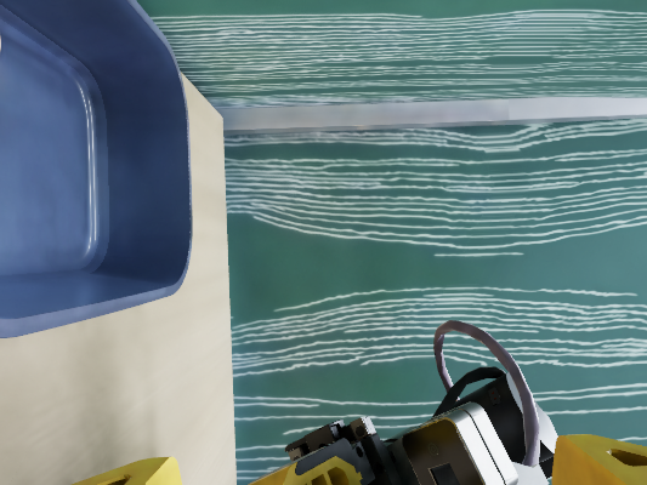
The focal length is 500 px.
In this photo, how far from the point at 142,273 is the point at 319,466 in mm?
170

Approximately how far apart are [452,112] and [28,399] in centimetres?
68.4

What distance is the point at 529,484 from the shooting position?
0.248 metres

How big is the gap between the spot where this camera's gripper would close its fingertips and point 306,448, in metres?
0.236

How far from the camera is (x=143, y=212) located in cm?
35.3

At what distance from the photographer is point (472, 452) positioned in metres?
0.227

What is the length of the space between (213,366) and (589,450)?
0.616 m

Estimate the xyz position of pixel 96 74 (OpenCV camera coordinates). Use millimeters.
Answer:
(-149, -111, 333)

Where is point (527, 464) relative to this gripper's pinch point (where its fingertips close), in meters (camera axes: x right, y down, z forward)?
(0.101, 0.076, 0.172)

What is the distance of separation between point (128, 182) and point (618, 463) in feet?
1.115

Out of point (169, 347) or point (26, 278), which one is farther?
point (169, 347)

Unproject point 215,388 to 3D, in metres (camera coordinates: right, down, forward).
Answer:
(-0.141, 0.191, 0.660)

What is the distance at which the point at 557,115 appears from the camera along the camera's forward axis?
2.538 feet

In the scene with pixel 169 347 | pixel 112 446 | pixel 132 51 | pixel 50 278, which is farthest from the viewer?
pixel 169 347

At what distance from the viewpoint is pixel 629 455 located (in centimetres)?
7.7

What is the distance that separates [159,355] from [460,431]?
323 millimetres

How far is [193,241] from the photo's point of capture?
1.931 ft

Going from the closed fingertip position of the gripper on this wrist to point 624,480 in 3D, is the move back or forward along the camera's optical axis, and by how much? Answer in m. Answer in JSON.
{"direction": "back", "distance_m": 0.023}

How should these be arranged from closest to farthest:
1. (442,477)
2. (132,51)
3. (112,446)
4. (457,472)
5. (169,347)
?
(457,472)
(442,477)
(132,51)
(112,446)
(169,347)

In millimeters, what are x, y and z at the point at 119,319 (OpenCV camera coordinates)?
(-157, 59, 390)

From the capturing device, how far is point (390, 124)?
784 millimetres

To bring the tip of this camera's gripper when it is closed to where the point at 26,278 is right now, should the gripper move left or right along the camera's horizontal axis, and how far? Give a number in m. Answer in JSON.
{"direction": "left", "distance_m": 0.159}

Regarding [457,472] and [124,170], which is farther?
[124,170]

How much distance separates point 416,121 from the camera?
30.78 inches

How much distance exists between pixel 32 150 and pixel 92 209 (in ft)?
0.232

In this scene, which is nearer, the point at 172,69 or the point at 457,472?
the point at 457,472

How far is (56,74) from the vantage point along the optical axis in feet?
1.007
